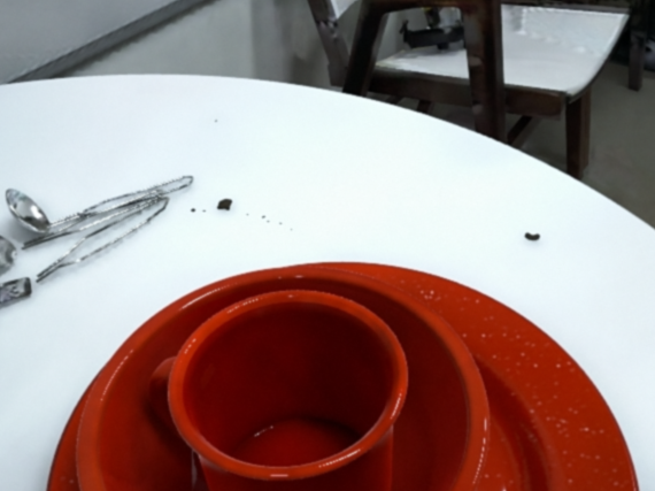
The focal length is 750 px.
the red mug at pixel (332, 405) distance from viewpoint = 36 cm.
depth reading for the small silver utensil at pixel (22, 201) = 53 cm.
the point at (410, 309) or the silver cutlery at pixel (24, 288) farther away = The silver cutlery at pixel (24, 288).
